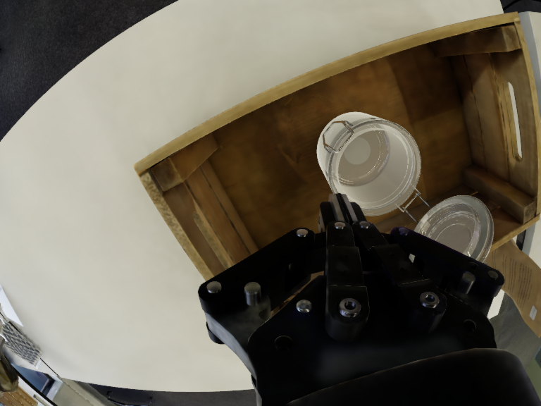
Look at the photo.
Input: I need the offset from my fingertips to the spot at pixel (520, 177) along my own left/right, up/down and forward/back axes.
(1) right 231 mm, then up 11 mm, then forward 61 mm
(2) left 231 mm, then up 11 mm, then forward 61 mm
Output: 1
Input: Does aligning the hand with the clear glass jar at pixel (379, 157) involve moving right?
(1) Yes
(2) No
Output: 1
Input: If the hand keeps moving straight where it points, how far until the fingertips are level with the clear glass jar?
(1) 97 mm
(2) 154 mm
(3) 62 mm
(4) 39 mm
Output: 2
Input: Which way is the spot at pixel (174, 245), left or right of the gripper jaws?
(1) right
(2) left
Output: 2
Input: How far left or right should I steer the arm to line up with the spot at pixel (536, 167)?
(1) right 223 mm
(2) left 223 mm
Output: 1
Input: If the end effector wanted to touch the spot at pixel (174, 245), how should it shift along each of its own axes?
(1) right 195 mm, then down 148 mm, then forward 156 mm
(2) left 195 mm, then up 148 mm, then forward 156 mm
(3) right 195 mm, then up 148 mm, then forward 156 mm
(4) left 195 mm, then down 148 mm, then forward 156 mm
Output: 4
